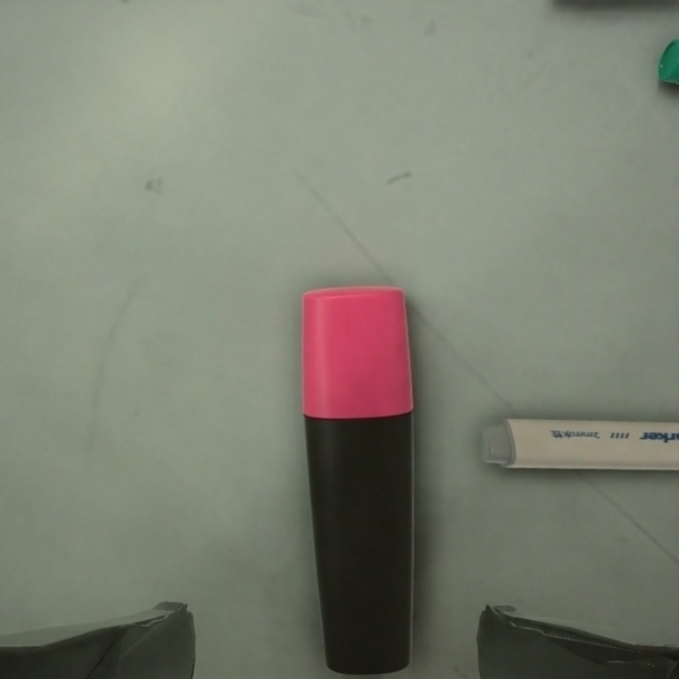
Q: whats the distance to the white pen at (588,447) from the gripper fingers
A: 75 mm.
Q: Measured only along the gripper's pointing direction, how far away from the fingertips is the black highlighter at (353,581)?
A: 30 mm.
Q: What's the horizontal offset of the pink highlighter cap at (334,332) from the tool tip in this view?
A: Left by 1 mm.
Q: would 20 mm of forward travel leave the gripper short of the pink highlighter cap at (334,332)
A: Yes.
Q: My camera shows the pink highlighter cap at (334,332); should I move up or down in this frame to point straight at it?
A: Up.
Q: left or right to line up w/ pixel (481,526)?
A: Right.
Q: How far apart are the fingertips and pixel (20,153)?
A: 132 mm.
